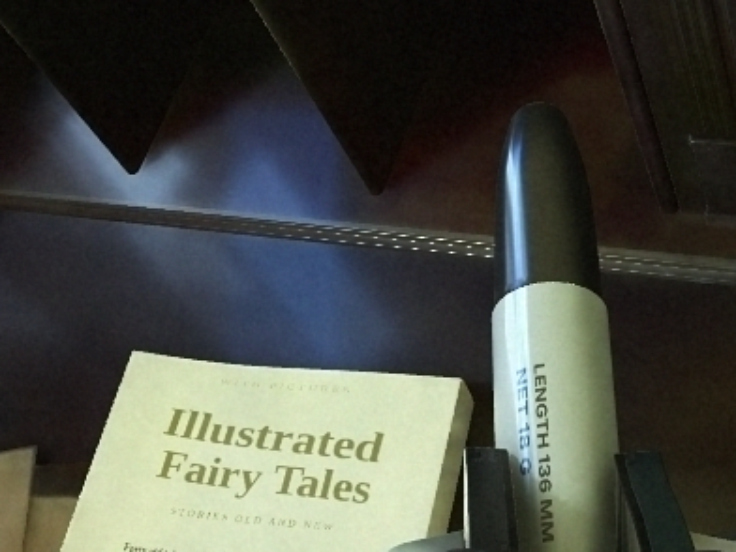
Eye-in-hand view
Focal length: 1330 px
How far apart are the surface at (577, 383) and the surface at (658, 228) in real space, point to point in cm? Roughly is fine.
About 27 centimetres apart.

Which one is less deep in the scene, the surface at (658, 228) or the surface at (577, 383)?
That's the surface at (577, 383).

What distance is the surface at (196, 295) from the camera at in cm? Roughly is fine.
I'd estimate 54 centimetres.

How much farther off is the surface at (6, 83) than the surface at (650, 494) in cm? Roughly is fine.
Something like 45 centimetres.

